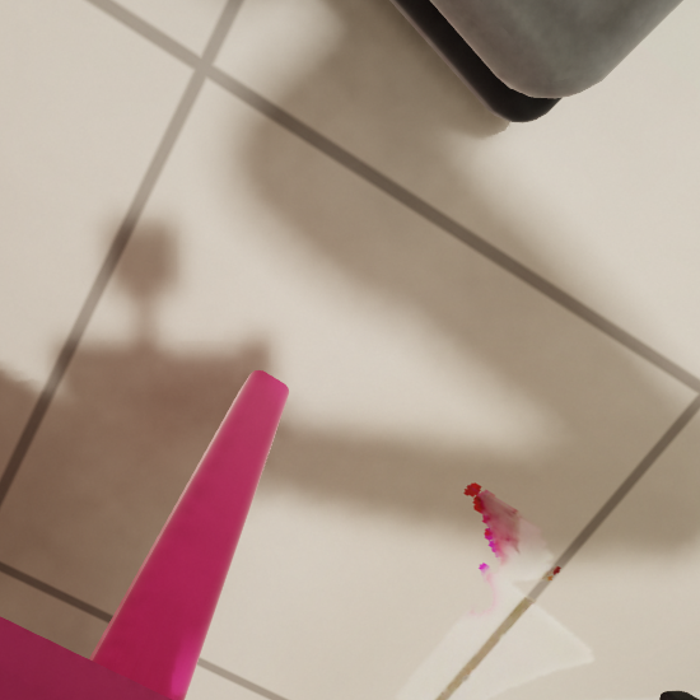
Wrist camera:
extra depth of the spot at (653, 5) over the spot at (93, 679)	7.6 inches
which nearer the spot at (163, 582) vs the spot at (437, 32)	the spot at (163, 582)
camera depth of the spot at (158, 647)	13.6 inches
the spot at (111, 633) depth value	13.4 inches
the spot at (437, 32) / the spot at (93, 679) distance	16.1 inches
d(the spot at (158, 647), the spot at (653, 5))	14.9 inches
